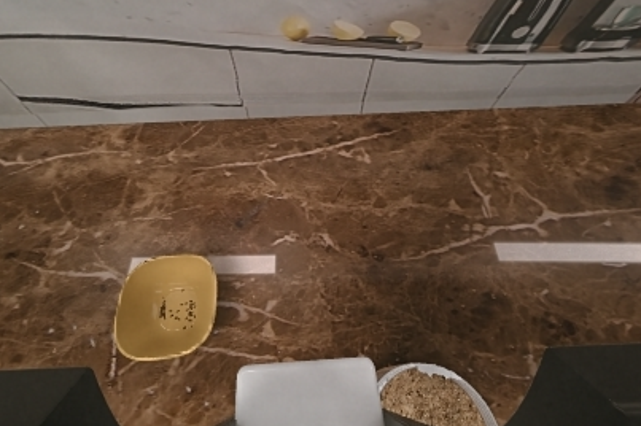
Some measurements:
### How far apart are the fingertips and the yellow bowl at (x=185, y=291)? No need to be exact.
Estimated at 0.24 m.

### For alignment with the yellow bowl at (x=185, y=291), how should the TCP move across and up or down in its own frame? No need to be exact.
Move 0.12 m left and 0.07 m down.

